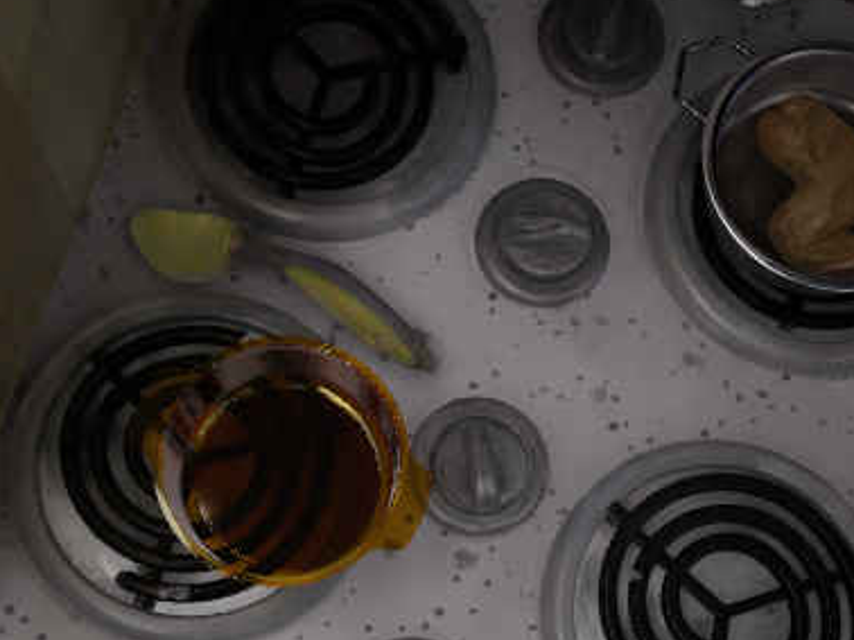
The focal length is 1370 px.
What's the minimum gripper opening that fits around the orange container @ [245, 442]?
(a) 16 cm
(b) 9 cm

b

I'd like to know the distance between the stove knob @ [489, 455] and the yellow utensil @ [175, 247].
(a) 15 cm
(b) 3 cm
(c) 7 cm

a

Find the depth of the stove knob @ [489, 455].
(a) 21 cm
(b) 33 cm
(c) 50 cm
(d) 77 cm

c

